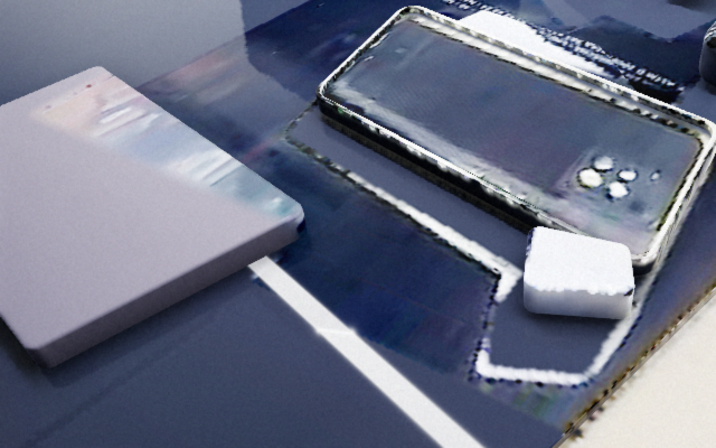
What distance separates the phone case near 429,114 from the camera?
13.1 in
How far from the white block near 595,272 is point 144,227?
6.6 in
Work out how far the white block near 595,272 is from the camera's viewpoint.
9.9 in
